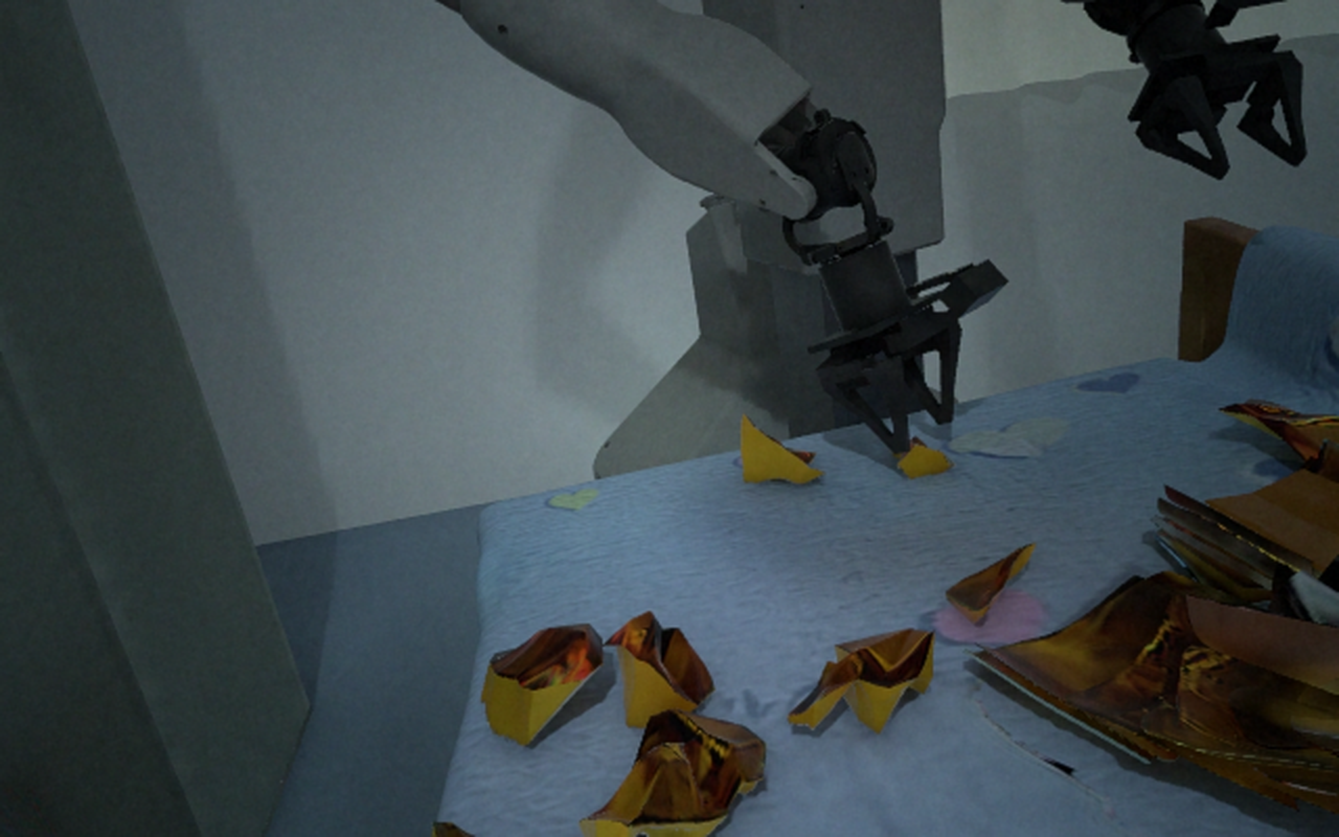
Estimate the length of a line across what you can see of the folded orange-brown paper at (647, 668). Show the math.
Physical span ≈ 4.5 cm
Endpoints: (621, 677), (696, 652)
Span in pixels = √((696 − 621)² + (677 − 652)²) = 79 px
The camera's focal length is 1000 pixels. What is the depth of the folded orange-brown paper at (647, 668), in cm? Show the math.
Depth = focal length × physical span / span in pixels = 1000 × 4.5 / 79 = 57.0 cm
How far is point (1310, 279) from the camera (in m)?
0.815
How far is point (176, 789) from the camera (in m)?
1.087
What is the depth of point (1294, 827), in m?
0.426
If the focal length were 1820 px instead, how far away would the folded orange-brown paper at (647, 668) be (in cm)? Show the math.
Depth = focal length × physical span / span in pixels = 1820 × 4.5 / 79 = 103.7 cm
